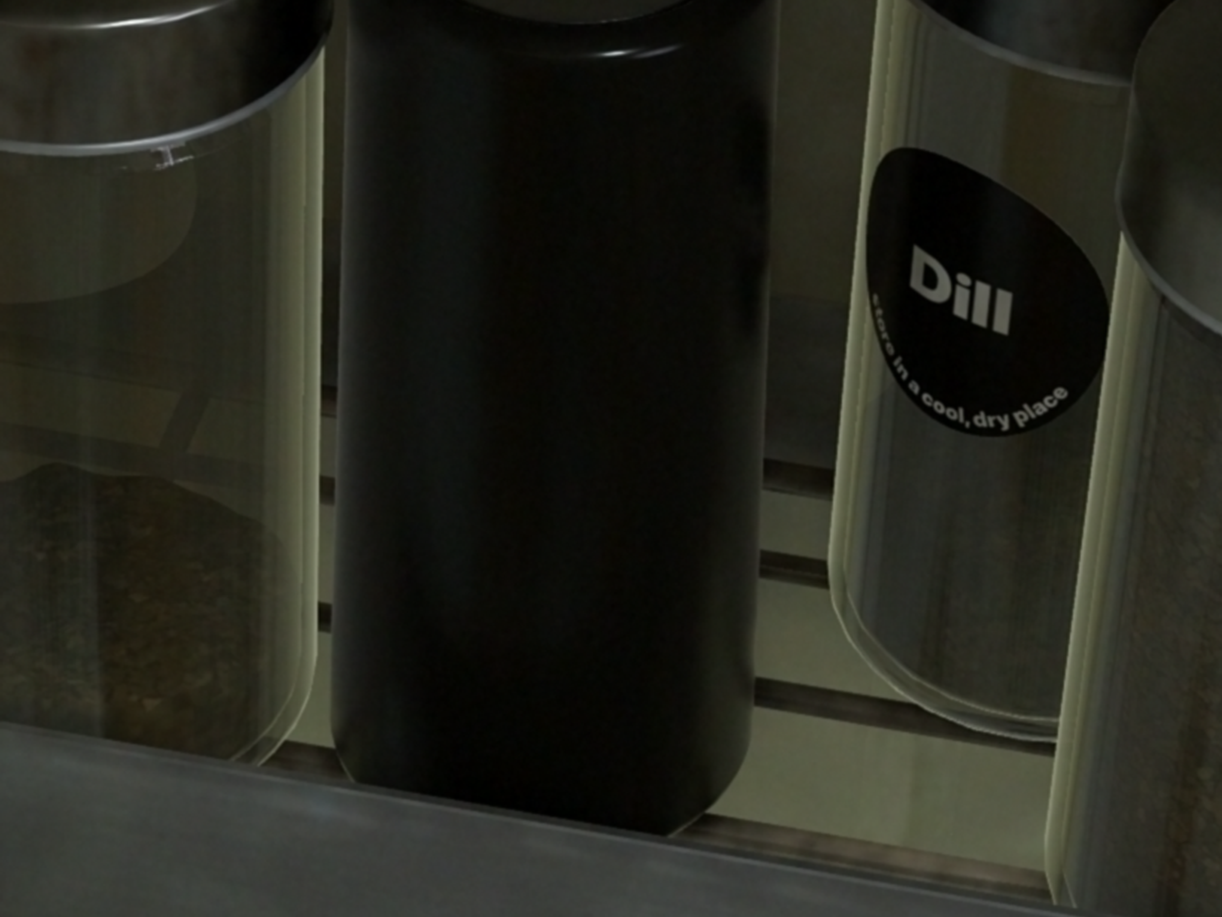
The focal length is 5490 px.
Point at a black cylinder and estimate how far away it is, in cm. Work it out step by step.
Pixel: (626, 519)
Opposite edges: (334, 545), (759, 561)
Size in the image = sqrt((759 - 334)^2 + (561 - 545)^2) = 425 px
Real size: about 3.9 cm
Distance = focal length * real size / size in the image = 5490 * 3.9 / 425 = 50.4 cm
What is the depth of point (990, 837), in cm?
59.7
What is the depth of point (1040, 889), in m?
0.515
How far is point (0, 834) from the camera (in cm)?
50.5
